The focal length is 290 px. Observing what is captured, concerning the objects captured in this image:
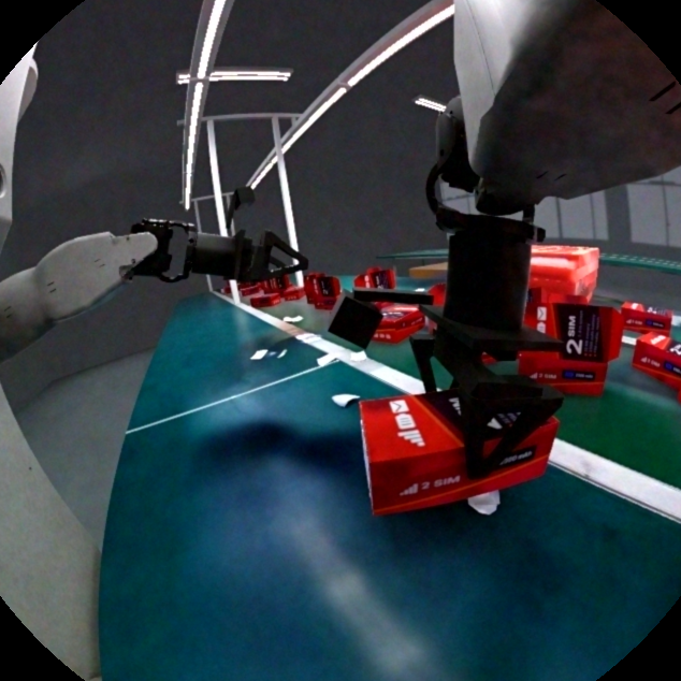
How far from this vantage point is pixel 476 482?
0.576ft

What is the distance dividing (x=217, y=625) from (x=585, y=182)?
0.344m

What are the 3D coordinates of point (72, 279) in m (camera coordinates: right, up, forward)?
(-0.319, 0.072, 0.241)

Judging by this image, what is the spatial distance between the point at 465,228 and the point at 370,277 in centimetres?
82.5

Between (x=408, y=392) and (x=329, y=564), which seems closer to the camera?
(x=329, y=564)

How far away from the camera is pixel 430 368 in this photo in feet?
0.781

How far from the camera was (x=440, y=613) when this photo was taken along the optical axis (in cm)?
12.5

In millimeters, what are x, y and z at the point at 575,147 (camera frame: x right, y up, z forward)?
(86, 71, 66)

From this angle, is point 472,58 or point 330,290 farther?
point 330,290

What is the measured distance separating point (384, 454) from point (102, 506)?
1.758m

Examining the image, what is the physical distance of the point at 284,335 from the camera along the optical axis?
839 millimetres

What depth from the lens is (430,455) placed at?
0.166m

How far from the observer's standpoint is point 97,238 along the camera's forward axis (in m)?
0.249

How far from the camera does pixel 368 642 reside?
0.114m

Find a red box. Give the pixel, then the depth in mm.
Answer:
[328, 287], 1081 mm

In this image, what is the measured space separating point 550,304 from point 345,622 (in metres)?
0.422

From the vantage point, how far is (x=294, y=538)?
20.9cm

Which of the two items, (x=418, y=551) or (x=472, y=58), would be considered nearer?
(x=472, y=58)

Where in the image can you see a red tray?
(570,258)
